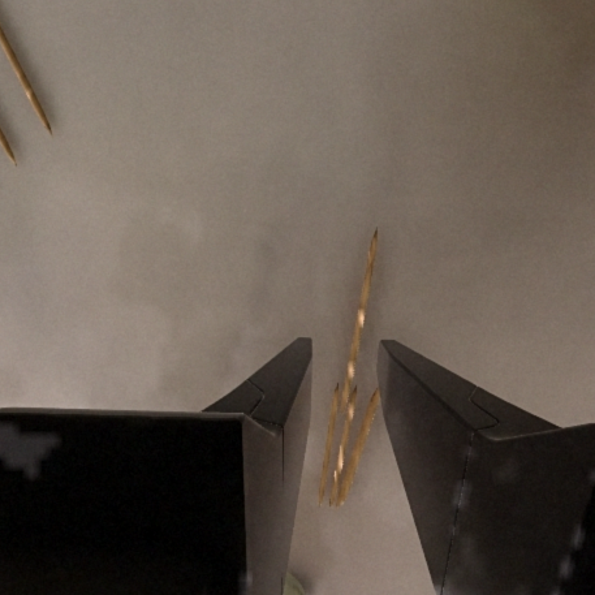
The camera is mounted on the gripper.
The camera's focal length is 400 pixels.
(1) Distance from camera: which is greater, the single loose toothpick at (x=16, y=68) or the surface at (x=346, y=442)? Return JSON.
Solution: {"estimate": "surface at (x=346, y=442)"}
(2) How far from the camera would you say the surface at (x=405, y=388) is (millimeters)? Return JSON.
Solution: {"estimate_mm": 85}
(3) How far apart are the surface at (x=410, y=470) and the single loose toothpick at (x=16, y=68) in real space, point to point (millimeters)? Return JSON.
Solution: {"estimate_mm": 155}
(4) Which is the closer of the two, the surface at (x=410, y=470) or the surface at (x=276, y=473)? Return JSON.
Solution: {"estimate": "surface at (x=276, y=473)"}
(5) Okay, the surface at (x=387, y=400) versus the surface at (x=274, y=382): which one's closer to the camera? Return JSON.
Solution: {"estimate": "surface at (x=274, y=382)"}
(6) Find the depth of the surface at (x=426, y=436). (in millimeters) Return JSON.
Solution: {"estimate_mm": 75}
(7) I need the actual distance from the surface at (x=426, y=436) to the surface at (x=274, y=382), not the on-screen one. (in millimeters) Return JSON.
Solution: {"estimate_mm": 30}
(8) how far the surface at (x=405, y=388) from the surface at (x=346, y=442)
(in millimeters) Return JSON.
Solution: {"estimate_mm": 82}
